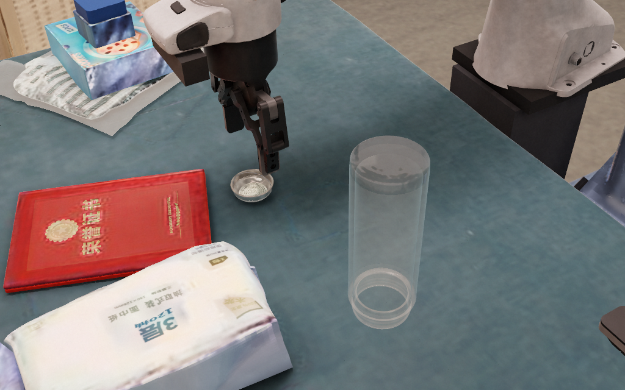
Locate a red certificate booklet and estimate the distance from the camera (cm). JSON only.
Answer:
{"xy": [61, 233], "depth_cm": 78.0}

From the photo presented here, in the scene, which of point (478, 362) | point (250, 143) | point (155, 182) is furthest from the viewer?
point (250, 143)

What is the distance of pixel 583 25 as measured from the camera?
0.93 m

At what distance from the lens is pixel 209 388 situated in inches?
23.76

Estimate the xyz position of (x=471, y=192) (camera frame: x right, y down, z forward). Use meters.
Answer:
(0.189, -0.003, 0.829)

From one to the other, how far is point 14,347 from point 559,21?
74.5cm

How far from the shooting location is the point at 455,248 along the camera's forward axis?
76.1cm

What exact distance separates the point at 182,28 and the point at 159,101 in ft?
1.22

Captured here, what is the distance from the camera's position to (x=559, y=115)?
1.01 m

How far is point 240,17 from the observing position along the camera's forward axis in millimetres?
644

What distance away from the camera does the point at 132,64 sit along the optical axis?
976 mm

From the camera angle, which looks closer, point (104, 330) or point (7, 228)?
point (104, 330)

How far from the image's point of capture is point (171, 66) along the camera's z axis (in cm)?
67.6

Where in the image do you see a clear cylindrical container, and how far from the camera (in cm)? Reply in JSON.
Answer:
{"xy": [378, 222], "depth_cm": 58.1}

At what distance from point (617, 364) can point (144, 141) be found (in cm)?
61.9

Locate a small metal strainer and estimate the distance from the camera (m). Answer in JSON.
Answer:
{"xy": [262, 186], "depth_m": 0.847}

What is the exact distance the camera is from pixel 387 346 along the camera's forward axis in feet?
2.19

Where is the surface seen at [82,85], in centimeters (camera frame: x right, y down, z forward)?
(-32.0, -15.3, 97.2)

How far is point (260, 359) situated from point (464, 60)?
1.985ft

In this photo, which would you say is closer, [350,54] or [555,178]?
[555,178]

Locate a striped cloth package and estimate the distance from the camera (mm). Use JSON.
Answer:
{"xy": [66, 97], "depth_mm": 977}
